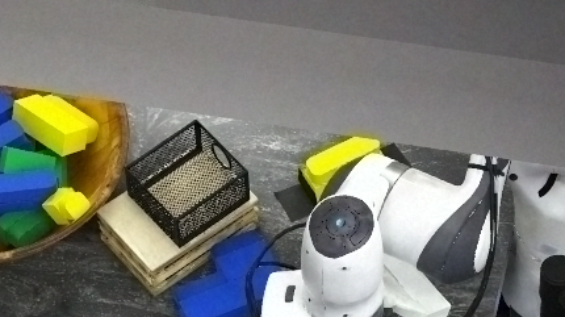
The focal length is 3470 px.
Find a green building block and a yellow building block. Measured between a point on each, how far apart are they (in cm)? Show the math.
Green building block: pixel (17, 157), depth ≈ 418.2 cm
Yellow building block: pixel (59, 133), depth ≈ 420.2 cm
Offset across the image ≈ 5.9 cm
Depth offset = 420.2 - 418.2 = 2.0 cm
Total distance = sqrt(offset across the image^2 + depth offset^2) = sqrt(5.9^2 + 2.0^2) = 6.2 cm
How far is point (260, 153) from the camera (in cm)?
425.4
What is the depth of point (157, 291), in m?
4.151
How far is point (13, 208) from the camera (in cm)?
418.7
